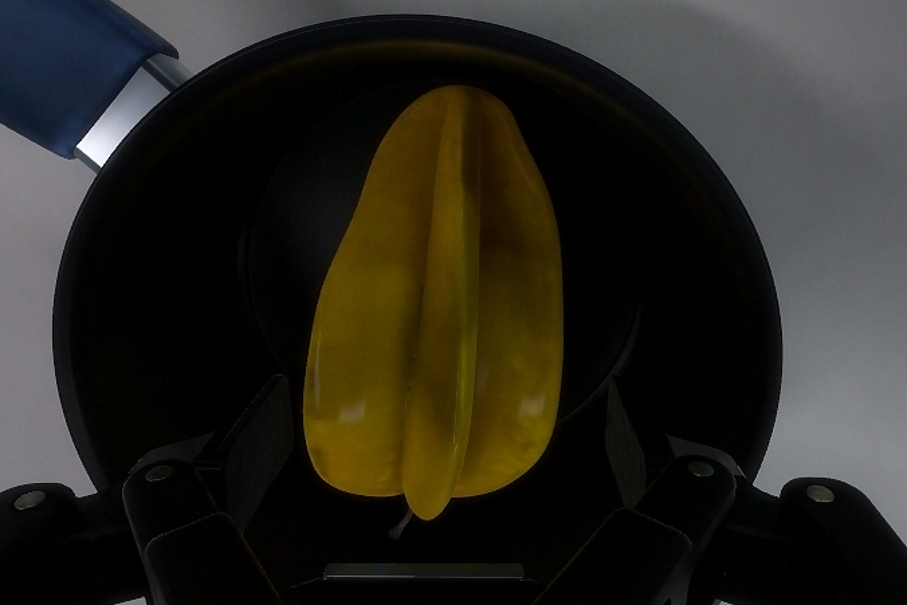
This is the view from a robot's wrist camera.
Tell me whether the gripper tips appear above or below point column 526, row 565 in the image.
above
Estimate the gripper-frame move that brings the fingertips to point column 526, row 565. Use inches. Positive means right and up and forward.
+0.9, -2.7, +0.4
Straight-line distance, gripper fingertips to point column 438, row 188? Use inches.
2.1
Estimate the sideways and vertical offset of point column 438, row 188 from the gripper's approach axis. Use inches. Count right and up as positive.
-0.1, +2.0
